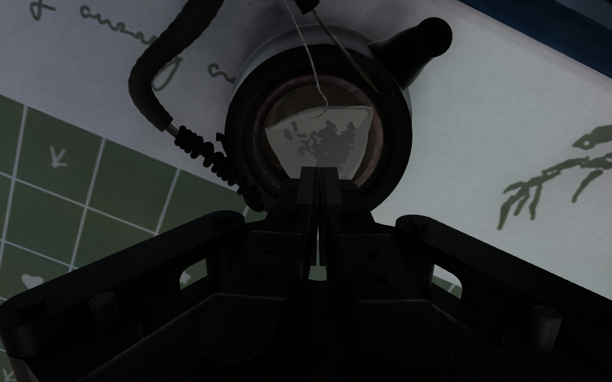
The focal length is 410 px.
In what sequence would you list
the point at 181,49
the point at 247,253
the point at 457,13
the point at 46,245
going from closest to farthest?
the point at 247,253
the point at 181,49
the point at 457,13
the point at 46,245

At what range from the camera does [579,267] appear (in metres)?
0.267

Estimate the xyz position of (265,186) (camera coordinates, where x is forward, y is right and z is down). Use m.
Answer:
(0.187, -0.018, -0.002)

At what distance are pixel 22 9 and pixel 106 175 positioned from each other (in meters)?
0.098

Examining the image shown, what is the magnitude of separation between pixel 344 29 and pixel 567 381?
0.541 feet

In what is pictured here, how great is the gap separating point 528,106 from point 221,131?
6.82 inches

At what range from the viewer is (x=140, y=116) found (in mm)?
238

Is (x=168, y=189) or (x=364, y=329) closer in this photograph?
(x=364, y=329)

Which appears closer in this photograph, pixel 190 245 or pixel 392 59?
pixel 190 245

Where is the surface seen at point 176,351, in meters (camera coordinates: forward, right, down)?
(0.069, -0.022, 0.027)

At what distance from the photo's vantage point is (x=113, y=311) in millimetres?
80

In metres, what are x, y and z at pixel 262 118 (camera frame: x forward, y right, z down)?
(0.174, -0.019, -0.031)

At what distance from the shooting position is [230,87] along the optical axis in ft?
0.754

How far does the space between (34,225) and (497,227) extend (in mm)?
300

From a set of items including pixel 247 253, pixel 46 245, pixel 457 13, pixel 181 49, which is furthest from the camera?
pixel 46 245

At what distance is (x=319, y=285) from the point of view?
0.285ft

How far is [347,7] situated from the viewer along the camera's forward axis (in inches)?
8.37

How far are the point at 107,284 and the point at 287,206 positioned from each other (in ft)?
0.166

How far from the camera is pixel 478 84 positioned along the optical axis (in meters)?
0.225

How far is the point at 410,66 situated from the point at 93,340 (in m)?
0.145

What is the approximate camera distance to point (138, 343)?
0.072m

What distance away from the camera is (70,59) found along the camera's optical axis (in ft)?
0.743

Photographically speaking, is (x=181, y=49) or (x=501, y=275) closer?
(x=501, y=275)
